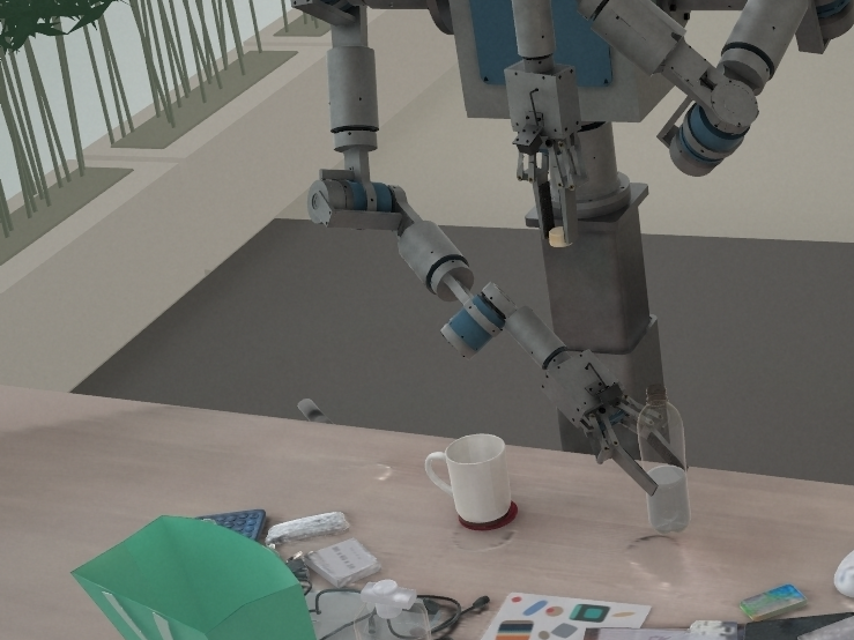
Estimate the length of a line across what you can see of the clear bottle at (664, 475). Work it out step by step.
True size ≈ 21.3 cm
Edges: (656, 383), (669, 532)
Apparent size = √((669 − 656)² + (532 − 383)²) = 150 px
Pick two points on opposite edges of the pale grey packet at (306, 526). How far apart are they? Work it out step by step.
True size ≈ 11.6 cm
Edges: (267, 535), (345, 519)
Apparent size = √((345 − 267)² + (535 − 519)²) = 80 px
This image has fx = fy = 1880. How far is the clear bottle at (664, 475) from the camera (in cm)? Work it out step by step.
Distance from the camera = focal length × true size ÷ apparent size = 1880 × 21.3 ÷ 150 = 267.0 cm
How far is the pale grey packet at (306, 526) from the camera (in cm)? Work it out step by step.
Distance from the camera = focal length × true size ÷ apparent size = 1880 × 11.6 ÷ 80 = 272.6 cm
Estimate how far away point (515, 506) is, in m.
2.762
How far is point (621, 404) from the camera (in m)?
2.607
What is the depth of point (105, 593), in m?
2.255
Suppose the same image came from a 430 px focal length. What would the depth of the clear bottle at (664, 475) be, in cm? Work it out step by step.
Distance from the camera = focal length × true size ÷ apparent size = 430 × 21.3 ÷ 150 = 61.1 cm
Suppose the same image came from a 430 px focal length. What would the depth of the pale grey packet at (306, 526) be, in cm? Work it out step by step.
Distance from the camera = focal length × true size ÷ apparent size = 430 × 11.6 ÷ 80 = 62.4 cm
